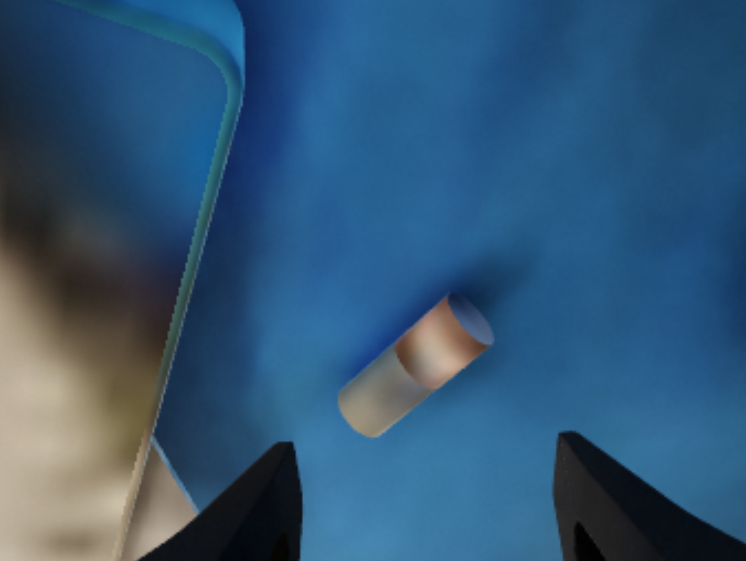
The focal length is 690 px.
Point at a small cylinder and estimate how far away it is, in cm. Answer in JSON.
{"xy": [405, 361], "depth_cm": 14.4}
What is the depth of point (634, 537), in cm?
7.8
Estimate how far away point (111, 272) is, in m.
0.100
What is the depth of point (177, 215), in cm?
9.5
